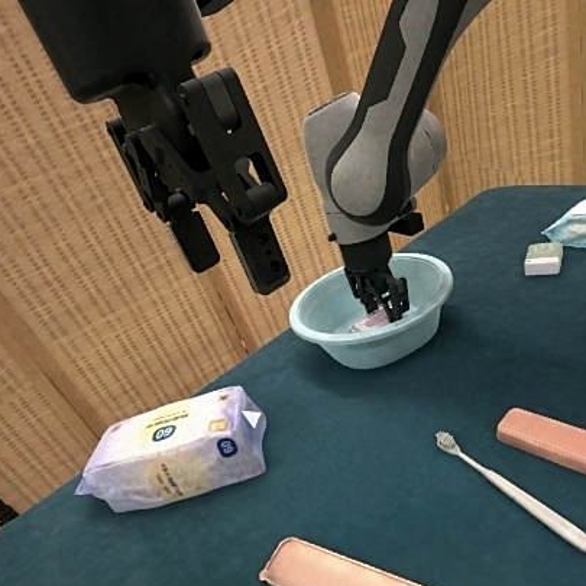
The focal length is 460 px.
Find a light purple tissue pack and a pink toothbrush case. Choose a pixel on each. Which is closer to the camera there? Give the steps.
Light purple tissue pack: pixel (180, 466), depth ~ 55.8 cm
Pink toothbrush case: pixel (556, 439), depth ~ 47.0 cm
Depths: 47.0 < 55.8
Closer to the camera: pink toothbrush case
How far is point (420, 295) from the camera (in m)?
0.775
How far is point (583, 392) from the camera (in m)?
0.529
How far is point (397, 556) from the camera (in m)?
0.438
